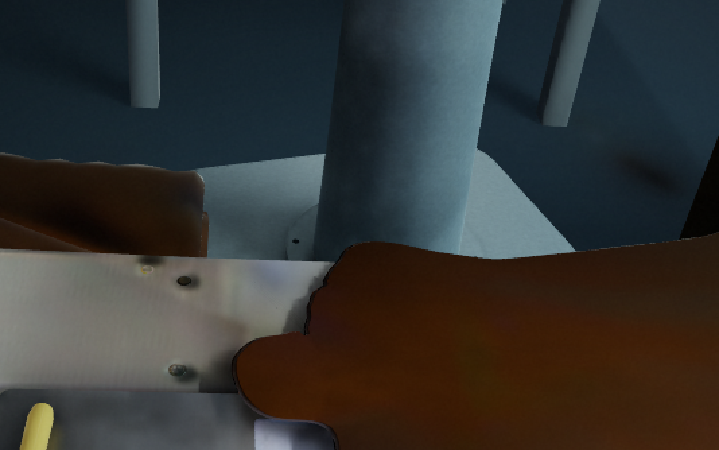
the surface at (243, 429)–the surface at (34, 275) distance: 16 cm
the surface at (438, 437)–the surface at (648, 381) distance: 10 cm
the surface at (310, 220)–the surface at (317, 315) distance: 72 cm
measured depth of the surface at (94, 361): 47 cm
